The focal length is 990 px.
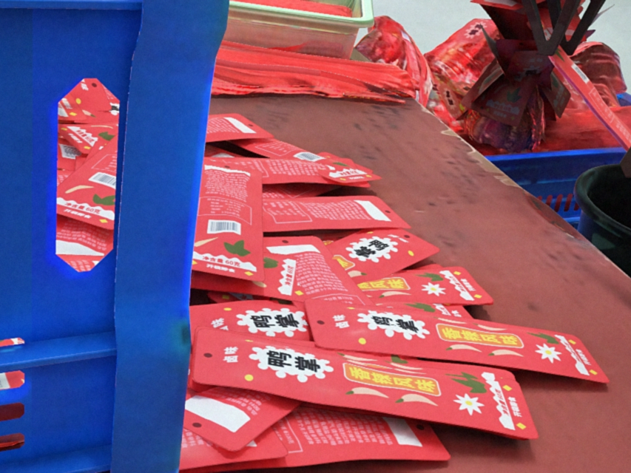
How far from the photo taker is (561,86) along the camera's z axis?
4.818ft

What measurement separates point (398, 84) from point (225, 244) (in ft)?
1.948

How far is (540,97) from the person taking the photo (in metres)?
1.451

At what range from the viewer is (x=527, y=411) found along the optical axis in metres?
0.688

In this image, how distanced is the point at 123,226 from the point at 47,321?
67 millimetres

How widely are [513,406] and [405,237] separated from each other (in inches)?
10.04

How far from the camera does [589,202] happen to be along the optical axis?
110.4 centimetres

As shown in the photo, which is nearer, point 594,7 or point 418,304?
point 418,304

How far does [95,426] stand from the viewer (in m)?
0.539

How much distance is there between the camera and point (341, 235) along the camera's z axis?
0.917m

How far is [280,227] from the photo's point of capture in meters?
0.865

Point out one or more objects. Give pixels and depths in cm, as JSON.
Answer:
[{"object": "red packet", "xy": [539, 349], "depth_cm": 75.9}]

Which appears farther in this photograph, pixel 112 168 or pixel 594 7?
pixel 594 7

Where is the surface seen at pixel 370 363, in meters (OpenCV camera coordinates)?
(0.039, 0.088, 0.691)

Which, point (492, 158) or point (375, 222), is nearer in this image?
point (375, 222)

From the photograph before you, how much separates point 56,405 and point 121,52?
0.633 feet

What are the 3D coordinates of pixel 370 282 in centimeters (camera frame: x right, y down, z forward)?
(4.6, 3.8, 82.4)

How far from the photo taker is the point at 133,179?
464 millimetres
